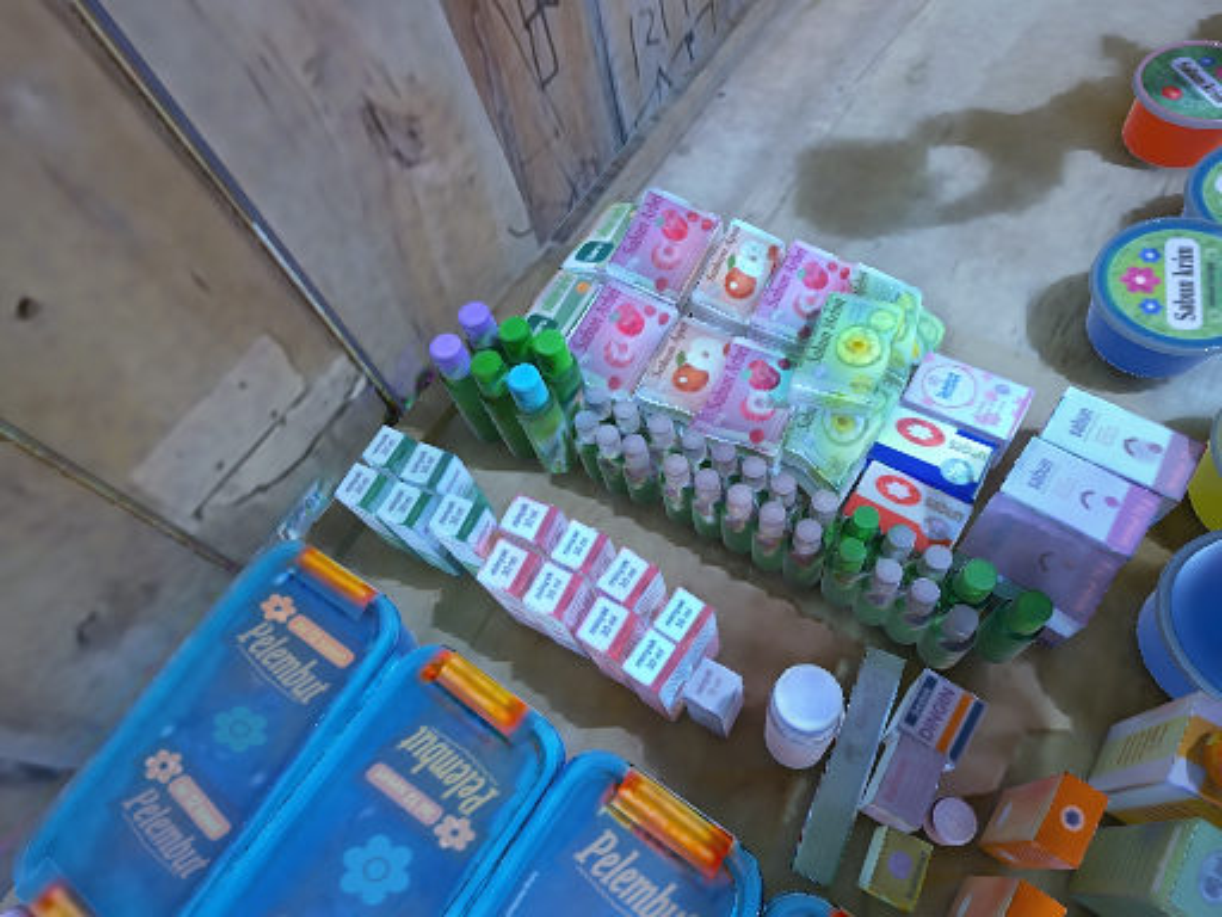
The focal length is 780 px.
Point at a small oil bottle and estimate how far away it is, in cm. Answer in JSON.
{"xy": [774, 550], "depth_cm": 52.2}
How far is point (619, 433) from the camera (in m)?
0.570
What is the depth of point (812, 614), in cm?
54.0
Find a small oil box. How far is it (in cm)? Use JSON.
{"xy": [368, 495], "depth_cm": 52.5}
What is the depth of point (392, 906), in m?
0.441
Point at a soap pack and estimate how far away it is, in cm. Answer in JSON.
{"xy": [676, 361], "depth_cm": 59.7}
